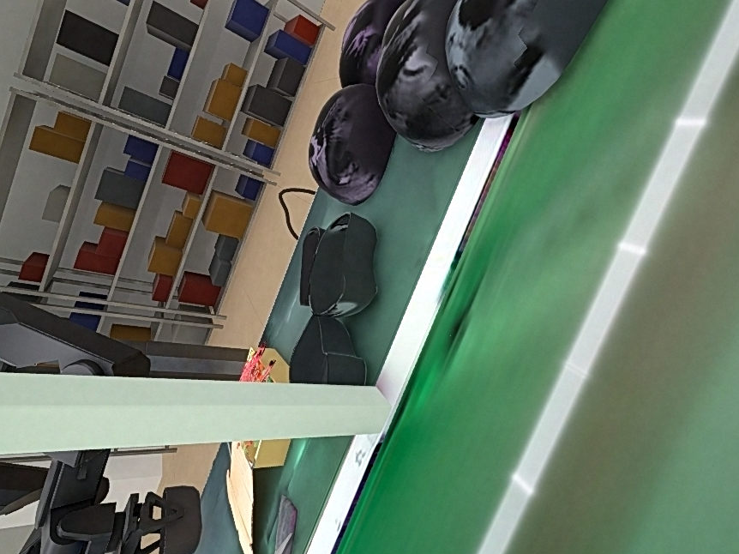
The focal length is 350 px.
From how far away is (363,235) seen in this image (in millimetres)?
532

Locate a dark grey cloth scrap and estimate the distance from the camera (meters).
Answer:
(285, 514), 0.602 meters

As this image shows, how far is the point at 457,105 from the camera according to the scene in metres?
0.412

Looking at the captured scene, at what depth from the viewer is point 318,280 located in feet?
1.889

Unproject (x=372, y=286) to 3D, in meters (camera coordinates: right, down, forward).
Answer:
(0.002, 0.009, 0.518)

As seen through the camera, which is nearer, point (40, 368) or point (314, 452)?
point (314, 452)

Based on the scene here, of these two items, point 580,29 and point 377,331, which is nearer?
point 580,29

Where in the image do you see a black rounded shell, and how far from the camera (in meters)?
(542, 15), 0.312 meters

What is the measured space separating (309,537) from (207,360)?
66.8cm

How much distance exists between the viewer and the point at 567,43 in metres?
0.329

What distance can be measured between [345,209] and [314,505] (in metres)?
0.460

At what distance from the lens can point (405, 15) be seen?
41.0cm

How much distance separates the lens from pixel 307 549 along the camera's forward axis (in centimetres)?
55.3

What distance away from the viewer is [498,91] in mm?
363

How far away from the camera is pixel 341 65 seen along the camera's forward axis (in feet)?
1.938

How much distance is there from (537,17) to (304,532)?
2.316ft

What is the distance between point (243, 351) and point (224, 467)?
0.402m

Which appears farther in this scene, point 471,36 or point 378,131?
point 378,131

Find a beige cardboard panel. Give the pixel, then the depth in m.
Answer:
[237,490], 0.720 m

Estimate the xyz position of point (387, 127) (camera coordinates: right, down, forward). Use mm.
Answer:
(29, -248, 550)
